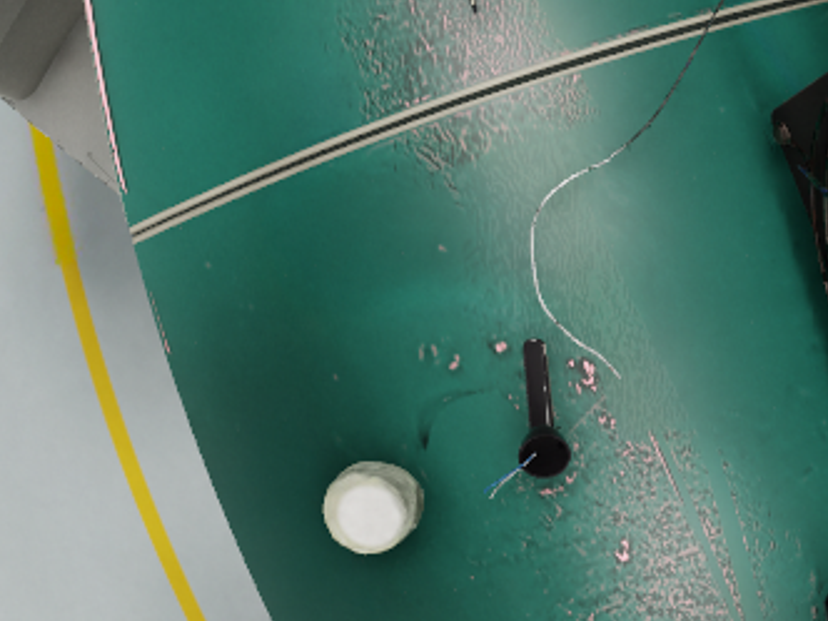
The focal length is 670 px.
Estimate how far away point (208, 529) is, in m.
0.941
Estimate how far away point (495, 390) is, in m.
0.178
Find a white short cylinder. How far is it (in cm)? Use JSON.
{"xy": [382, 519], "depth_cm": 16.7}
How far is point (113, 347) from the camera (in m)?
0.945
